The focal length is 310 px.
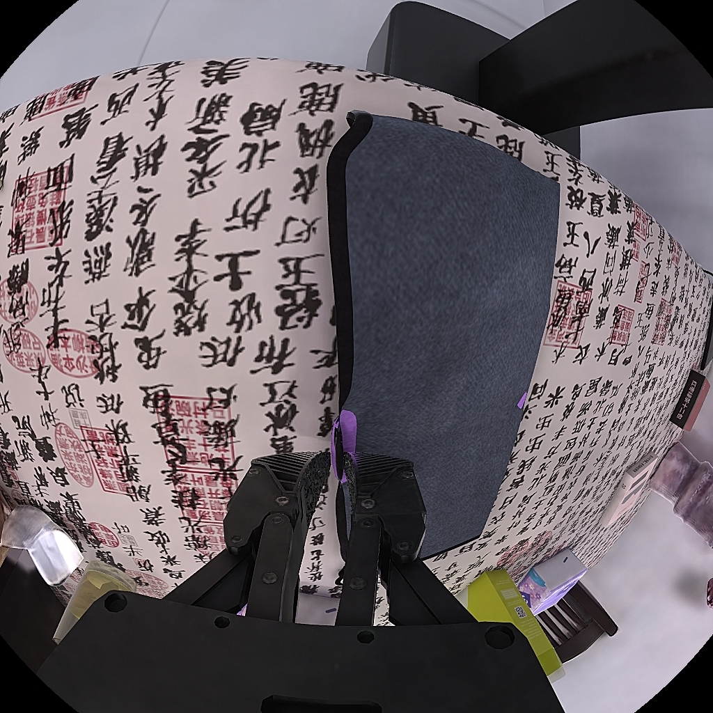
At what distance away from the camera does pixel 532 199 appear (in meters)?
0.13

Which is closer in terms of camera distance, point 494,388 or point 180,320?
point 180,320

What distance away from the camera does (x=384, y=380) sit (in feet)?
0.49

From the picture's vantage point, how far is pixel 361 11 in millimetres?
558

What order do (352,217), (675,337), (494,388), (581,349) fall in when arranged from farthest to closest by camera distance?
(675,337), (581,349), (494,388), (352,217)

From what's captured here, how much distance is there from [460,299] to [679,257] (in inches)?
14.22

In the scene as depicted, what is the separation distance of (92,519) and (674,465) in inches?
34.82

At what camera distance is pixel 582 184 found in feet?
0.52

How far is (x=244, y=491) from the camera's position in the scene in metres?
0.10

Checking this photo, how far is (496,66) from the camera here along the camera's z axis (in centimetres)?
39.4

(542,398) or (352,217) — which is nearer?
(352,217)

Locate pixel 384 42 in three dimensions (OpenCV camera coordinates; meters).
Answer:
(0.060, -0.683, 0.430)

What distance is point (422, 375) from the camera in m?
0.15

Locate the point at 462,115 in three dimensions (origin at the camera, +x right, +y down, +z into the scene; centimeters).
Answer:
(5.9, -13.5, 13.0)

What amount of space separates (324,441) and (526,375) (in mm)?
141

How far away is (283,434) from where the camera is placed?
176 mm

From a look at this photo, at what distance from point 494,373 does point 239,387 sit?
146mm

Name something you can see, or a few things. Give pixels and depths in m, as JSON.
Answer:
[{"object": "small white box", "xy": [628, 484], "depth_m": 0.328}, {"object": "purple tissue pack", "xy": [543, 590], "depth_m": 0.323}]
